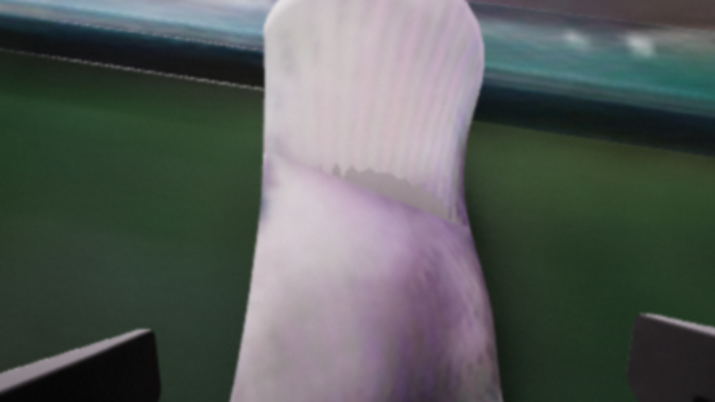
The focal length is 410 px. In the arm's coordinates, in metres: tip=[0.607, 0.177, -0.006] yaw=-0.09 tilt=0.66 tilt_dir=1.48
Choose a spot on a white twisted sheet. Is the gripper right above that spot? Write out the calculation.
White twisted sheet: at (352, 260)
Going straight down, the gripper lands at: (385, 357)
Error right in the picture ≈ -0.009 m
Error up in the picture ≈ 0.024 m
Picture right, in the arm's axes = (cos(yaw), sin(yaw)) = (cos(-0.09), sin(-0.09)) = (0.996, -0.090)
Picture up, in the arm's axes = (-sin(yaw), cos(yaw)) = (0.090, 0.996)
Move = error right · picture right + error up · picture up = -0.009 · (0.996, -0.090) + 0.024 · (0.090, 0.996) = (-0.007, 0.025) m
Goal = tip + move = (0.607, 0.177) + (-0.007, 0.025) = (0.600, 0.202) m
Length of the move = √((-0.007)² + 0.025²) = 0.026 m
Lined up (within 0.02 m)? 0.026 ≥ 0.02, so no
